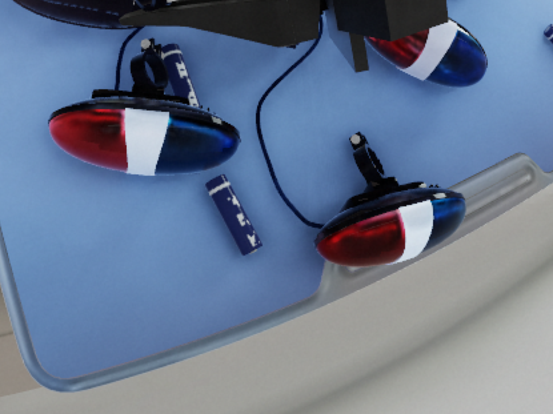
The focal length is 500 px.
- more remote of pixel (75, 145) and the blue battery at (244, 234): The blue battery at (244, 234).
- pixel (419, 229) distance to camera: 28.5 cm.
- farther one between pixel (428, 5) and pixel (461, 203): Pixel (461, 203).
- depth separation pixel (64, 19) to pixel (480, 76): 10.5 cm.
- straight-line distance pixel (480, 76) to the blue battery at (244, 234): 21.3 cm.
